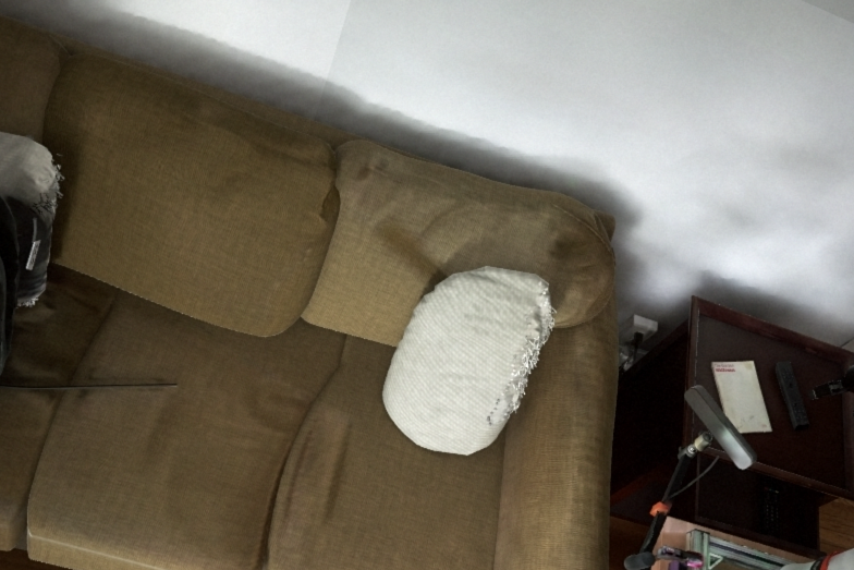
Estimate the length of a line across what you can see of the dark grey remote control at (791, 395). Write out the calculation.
Actual size ≈ 18.1 cm
Endpoints: (781, 361), (802, 430)
Size in pixels = √((802 - 781)² + (430 - 361)²) = 72 px
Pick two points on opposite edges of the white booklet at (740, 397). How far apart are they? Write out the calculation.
Actual size ≈ 18.6 cm
Endpoints: (731, 362), (750, 432)
Size in pixels = √((750 - 731)² + (432 - 362)²) = 73 px
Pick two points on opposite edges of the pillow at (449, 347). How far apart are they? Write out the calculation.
Actual size ≈ 29.3 cm
Endpoints: (405, 328), (527, 381)
Size in pixels = √((527 - 405)² + (381 - 328)²) = 133 px
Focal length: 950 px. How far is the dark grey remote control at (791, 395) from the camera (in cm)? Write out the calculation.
Distance from the camera = focal length × actual size / size in pixels = 950 × 18.1 / 72 = 238.8 cm
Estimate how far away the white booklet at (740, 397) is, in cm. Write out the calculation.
Distance from the camera = focal length × actual size / size in pixels = 950 × 18.6 / 73 = 242.1 cm
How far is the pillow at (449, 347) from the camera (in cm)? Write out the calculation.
Distance from the camera = focal length × actual size / size in pixels = 950 × 29.3 / 133 = 209.3 cm
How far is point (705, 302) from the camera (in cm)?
241.8
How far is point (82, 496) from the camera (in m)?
1.837
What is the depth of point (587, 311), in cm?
215.2
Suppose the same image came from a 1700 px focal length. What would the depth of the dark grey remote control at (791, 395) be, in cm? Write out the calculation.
Distance from the camera = focal length × actual size / size in pixels = 1700 × 18.1 / 72 = 427.4 cm
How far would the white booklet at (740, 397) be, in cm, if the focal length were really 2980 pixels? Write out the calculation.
Distance from the camera = focal length × actual size / size in pixels = 2980 × 18.6 / 73 = 759.3 cm
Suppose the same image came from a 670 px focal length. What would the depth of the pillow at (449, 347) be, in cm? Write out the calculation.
Distance from the camera = focal length × actual size / size in pixels = 670 × 29.3 / 133 = 147.6 cm
